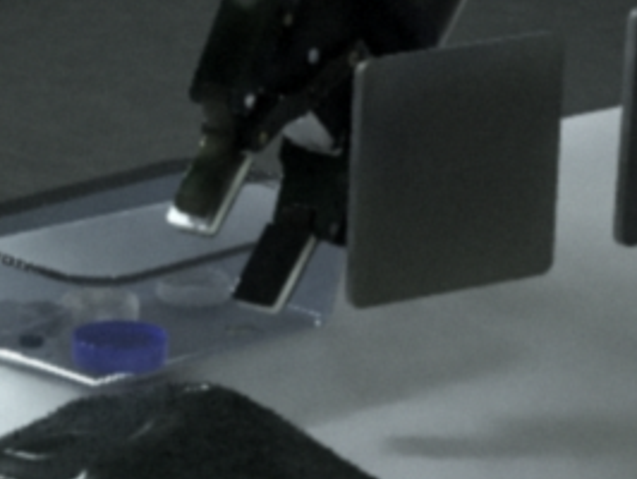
the depth at the dark green cloth @ (233, 456)?
2.13m
Is the separation between the point at (463, 470) and the camera under 3.8m? Reply YES or NO.
YES
Would the point at (355, 283) be farther from the viewpoint than the point at (295, 434)? Reply YES or NO.
NO
What's the distance to the point at (401, 432) from the camera position?
2.22m
i need the depth for the point at (635, 470)
2.18m
